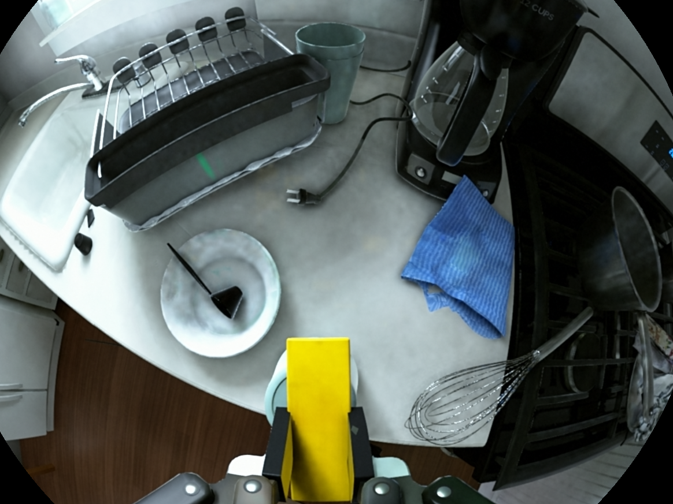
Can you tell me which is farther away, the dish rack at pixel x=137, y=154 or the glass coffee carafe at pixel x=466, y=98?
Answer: The more distant is the dish rack.
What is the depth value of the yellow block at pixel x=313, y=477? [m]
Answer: I'd say 0.083 meters.
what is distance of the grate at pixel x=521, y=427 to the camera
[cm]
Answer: 21.0 centimeters or so.
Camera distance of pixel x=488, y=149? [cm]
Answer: It's roughly 32.6 centimeters from the lens.
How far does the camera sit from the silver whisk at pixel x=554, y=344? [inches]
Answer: Roughly 8.8 inches from the viewpoint.
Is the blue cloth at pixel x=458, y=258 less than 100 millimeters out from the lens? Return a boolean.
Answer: False
